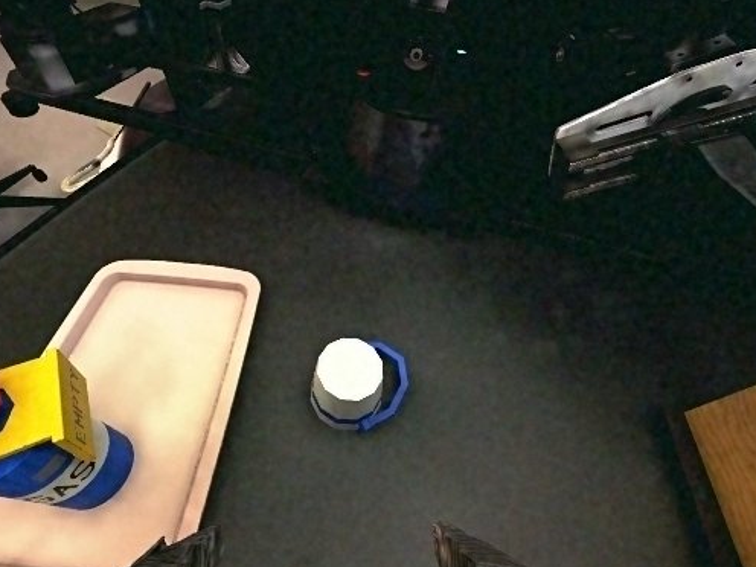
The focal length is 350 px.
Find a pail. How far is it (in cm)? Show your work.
Position in the image: (352, 360)
Endpoints: (353, 429), (366, 341)
Span in the image = sqrt((366 - 353)^2 + (429 - 341)^2) = 89 px
Actual span ≈ 6.2 cm
Depth = focal length * actual span / span in the image = 350 * 6.2 / 89 = 24.4 cm
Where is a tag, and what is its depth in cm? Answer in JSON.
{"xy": [61, 404], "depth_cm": 14.8}
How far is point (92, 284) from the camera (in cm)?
29.7
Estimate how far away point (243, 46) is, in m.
0.556
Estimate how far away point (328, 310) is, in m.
0.303
